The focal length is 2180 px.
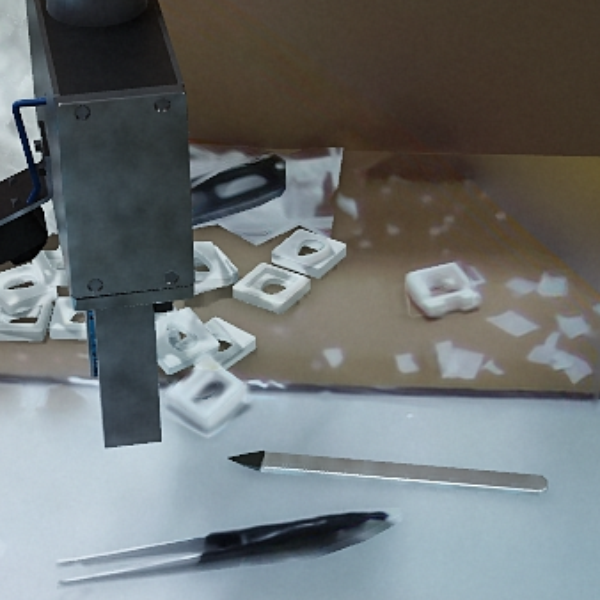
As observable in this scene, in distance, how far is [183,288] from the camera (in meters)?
0.769

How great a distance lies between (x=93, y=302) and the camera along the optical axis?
76.5 centimetres

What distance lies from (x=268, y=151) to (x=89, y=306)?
45.9 centimetres

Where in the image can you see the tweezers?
(297, 536)

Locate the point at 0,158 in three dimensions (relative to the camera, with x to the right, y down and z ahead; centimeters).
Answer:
(-14.7, -6.9, 107.1)

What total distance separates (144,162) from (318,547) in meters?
0.257

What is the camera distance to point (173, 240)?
75.7cm

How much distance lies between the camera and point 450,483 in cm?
97.2

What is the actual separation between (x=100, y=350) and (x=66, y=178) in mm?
110

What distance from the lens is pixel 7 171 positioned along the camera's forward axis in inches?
42.59

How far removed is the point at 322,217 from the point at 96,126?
43.4 cm

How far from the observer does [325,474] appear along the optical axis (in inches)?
38.59

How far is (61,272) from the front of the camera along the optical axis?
1080mm

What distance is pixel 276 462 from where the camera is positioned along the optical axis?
98.7cm

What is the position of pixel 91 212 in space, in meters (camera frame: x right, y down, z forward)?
(-0.071, -0.030, 0.745)
